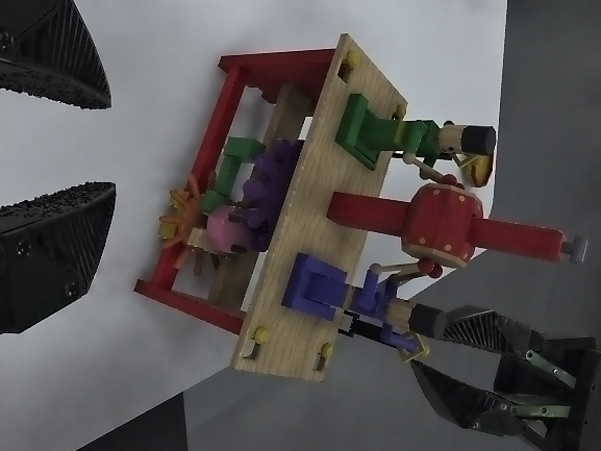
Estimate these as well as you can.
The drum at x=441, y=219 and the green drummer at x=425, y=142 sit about five centimetres from each other.
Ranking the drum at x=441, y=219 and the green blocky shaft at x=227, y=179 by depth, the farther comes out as the green blocky shaft.
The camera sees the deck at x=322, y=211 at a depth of thirty centimetres.
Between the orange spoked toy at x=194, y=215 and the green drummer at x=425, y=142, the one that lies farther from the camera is the orange spoked toy.
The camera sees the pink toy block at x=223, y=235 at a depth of thirty centimetres.
